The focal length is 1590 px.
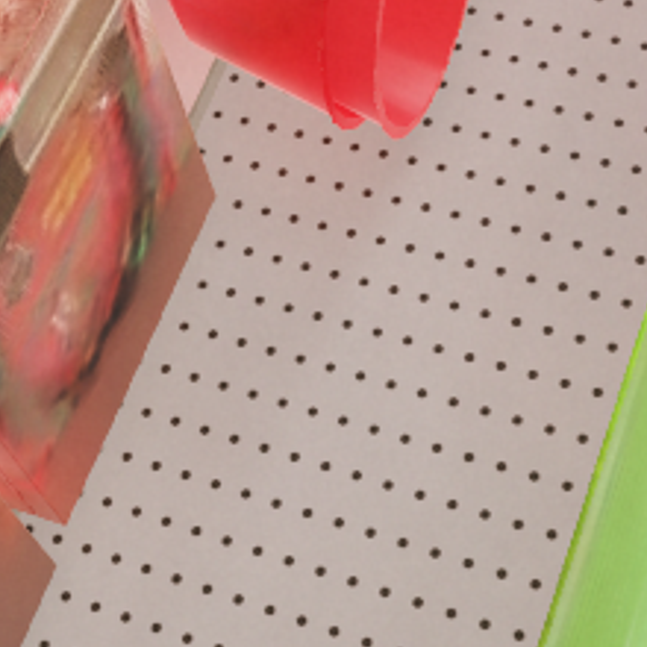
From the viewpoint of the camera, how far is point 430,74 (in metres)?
0.830

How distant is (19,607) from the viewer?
2.277 ft

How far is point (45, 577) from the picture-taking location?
0.714 m

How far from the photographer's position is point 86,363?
27.33 inches

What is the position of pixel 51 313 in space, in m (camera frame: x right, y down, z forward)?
(-0.111, -0.004, 0.645)

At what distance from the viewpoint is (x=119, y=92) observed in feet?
2.151

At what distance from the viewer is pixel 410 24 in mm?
840

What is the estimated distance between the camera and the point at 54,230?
628 millimetres

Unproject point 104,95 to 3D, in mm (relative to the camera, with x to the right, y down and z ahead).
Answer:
(-89, -93, 643)

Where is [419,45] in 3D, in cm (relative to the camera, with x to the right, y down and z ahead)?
(5.0, -14.6, 83.7)

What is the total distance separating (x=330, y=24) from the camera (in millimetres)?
716

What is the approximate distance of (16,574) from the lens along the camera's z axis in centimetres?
68.1
